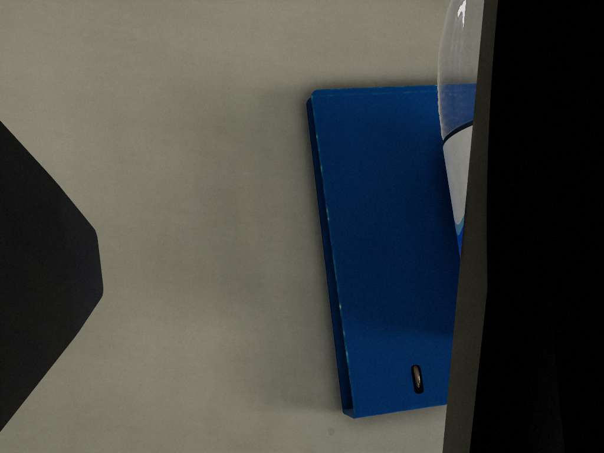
(1) I'd like the distance from the camera to pixel (213, 127). [inches]
Solution: approx. 12.0 inches
(2) Quick one: pixel (40, 267) or pixel (230, 271), which is farther out from the camera?
Solution: pixel (230, 271)
(3) For this image, determine the depth of pixel (168, 317). [inches]
Solution: approx. 11.3 inches
(4) Order pixel (379, 10) and pixel (506, 417) by distance to the camera: which is closest?
Solution: pixel (506, 417)
(5) Let me check the distance from pixel (379, 10) to pixel (40, 267). [inches]
Solution: approx. 11.3 inches
(6) How distant is pixel (230, 271) from pixel (390, 165) in inches?
Solution: approx. 3.6 inches
(7) what is distance of pixel (390, 165) to the camera
[inches]
Solution: approx. 11.9 inches
